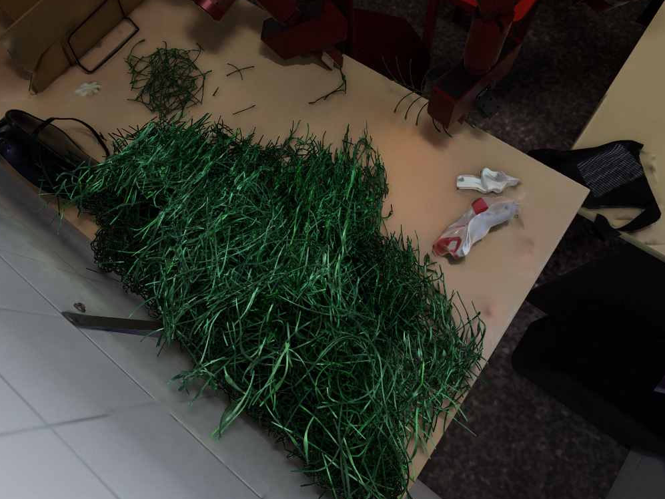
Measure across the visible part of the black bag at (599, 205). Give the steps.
Real size ~ 17.6 cm
Edge pixels: (584, 148), (608, 239)
Size in pixels = sqrt((608 - 584)**2 + (239 - 148)**2) = 94 px
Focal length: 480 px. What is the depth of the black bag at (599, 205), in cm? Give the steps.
Distance from the camera = focal length * real size / size in pixels = 480 * 17.6 / 94 = 89.9 cm
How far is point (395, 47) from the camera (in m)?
1.63
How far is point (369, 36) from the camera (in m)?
1.66
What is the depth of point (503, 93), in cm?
179.7
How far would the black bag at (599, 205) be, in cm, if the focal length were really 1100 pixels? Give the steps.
Distance from the camera = focal length * real size / size in pixels = 1100 * 17.6 / 94 = 206.0 cm
